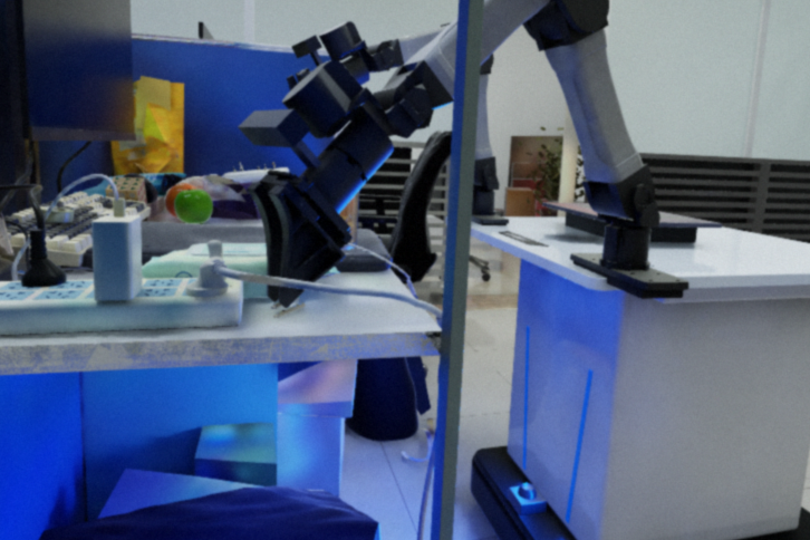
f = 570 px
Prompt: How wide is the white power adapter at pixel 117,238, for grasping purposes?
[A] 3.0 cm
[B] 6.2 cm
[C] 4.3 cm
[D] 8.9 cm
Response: [C]

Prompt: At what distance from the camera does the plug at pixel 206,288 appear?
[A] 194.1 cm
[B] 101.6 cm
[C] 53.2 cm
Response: [C]

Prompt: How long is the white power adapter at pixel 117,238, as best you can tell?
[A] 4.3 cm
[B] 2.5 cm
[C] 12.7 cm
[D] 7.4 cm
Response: [D]

